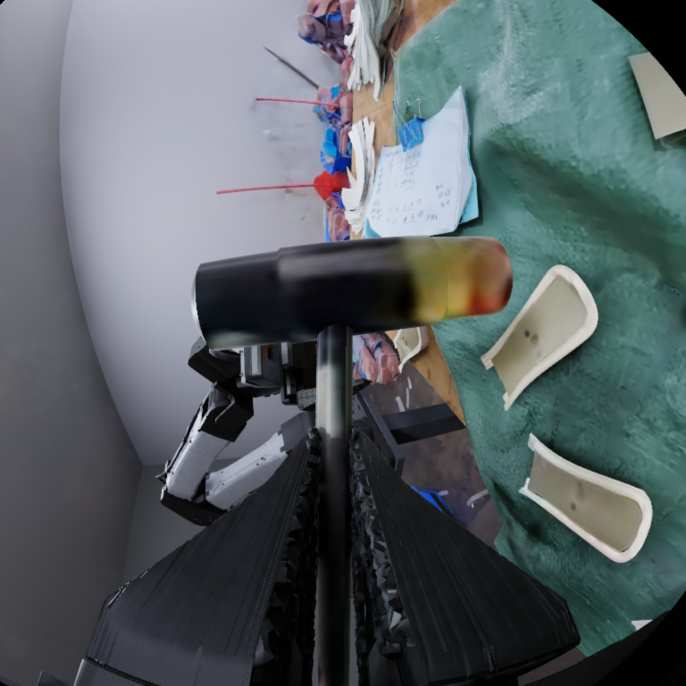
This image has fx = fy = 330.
For alignment with the blue binder clip, would you move the gripper left or right?
Right

The blue binder clip: still ahead of the fingertips after they advance 55cm in the direction they face? Write 1 for yes and 0 for no.
0

up or down, gripper frame, gripper line to the blue binder clip, how far
15.3cm up

